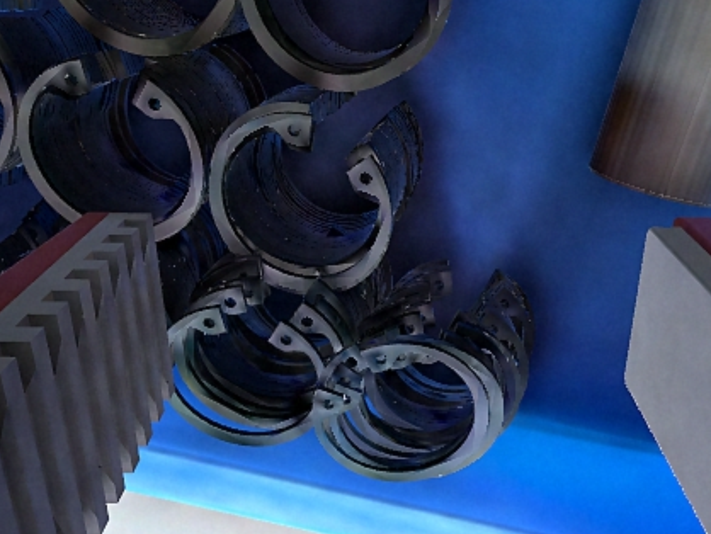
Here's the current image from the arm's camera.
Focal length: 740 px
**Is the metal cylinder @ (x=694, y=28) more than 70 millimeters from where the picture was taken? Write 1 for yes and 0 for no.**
1

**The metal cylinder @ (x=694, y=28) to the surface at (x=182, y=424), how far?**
131 millimeters

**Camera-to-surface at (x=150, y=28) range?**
146 millimeters

